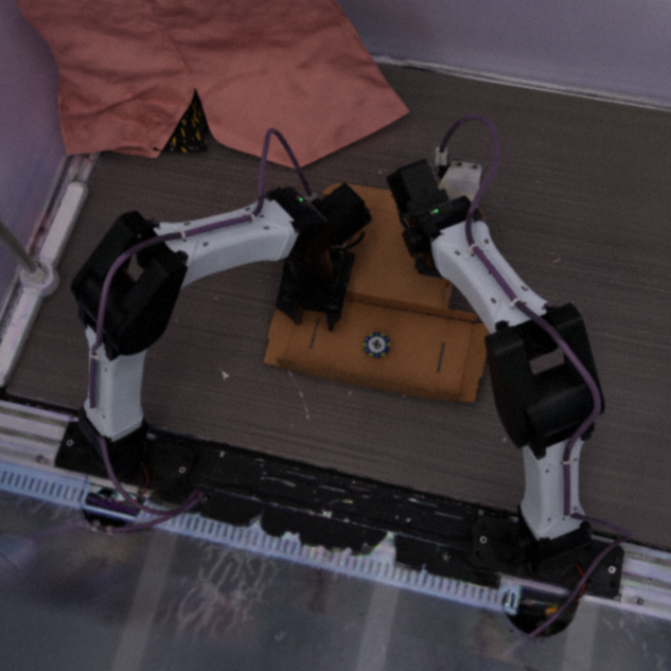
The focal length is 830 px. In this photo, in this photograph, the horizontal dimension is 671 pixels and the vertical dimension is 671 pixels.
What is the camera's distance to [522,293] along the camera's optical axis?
2.689 feet

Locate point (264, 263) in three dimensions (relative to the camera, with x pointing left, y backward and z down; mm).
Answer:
(111, -1316, -113)

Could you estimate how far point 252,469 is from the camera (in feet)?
3.92

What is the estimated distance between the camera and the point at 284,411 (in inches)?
48.19

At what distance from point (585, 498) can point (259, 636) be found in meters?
0.48

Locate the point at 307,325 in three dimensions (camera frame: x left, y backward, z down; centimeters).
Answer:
(4.2, -126.9, -1.4)

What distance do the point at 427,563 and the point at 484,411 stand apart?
0.23 meters

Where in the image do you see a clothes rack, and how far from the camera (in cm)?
(43, 279), 131.7 cm

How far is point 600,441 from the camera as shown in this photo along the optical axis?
3.829ft

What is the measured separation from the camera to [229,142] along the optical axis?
1377 mm

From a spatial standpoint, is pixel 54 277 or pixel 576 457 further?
pixel 54 277

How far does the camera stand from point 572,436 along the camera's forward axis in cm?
81.4

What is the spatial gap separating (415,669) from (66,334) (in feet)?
2.35

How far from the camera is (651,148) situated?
4.369 feet

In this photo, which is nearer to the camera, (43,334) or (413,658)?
(413,658)

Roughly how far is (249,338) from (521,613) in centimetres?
55.6

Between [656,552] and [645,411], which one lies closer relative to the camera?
[656,552]

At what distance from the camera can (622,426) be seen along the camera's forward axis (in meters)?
1.17
